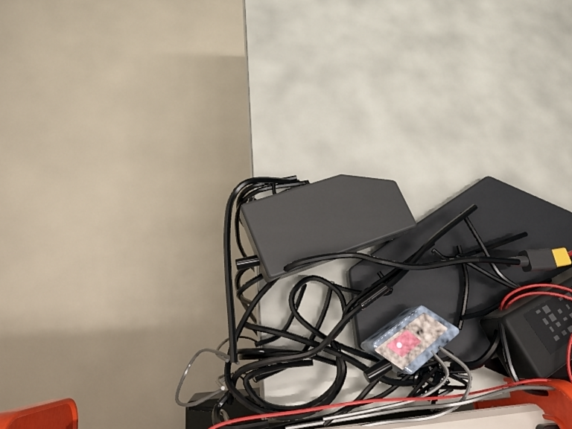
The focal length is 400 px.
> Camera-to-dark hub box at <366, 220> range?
Looking through the camera, the dark hub box at <366, 220> is about 13.8 inches away.
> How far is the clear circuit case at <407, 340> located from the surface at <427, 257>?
The straight-line distance between the clear circuit case at <407, 340> and the surface at <427, 257> is 3.7 inches.
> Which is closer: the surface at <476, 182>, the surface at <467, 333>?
Between the surface at <476, 182> and the surface at <467, 333>, the lens is nearest to the surface at <467, 333>.
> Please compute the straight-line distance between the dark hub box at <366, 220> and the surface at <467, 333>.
The distance from the dark hub box at <366, 220> to the surface at <467, 333> is 5.5 inches.
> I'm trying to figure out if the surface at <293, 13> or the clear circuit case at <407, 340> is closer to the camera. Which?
Depth-wise, of the surface at <293, 13> and the clear circuit case at <407, 340>, the nearer is the clear circuit case at <407, 340>.
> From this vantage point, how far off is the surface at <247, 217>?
The depth of the surface at <247, 217> is 13.2 inches.
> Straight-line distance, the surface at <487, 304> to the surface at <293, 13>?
Measured in 3D, the distance from the surface at <487, 304> to the surface at <293, 13> is 15.2 inches.
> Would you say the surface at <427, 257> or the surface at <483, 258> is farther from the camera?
As for the surface at <427, 257> and the surface at <483, 258>, the farther away is the surface at <427, 257>.
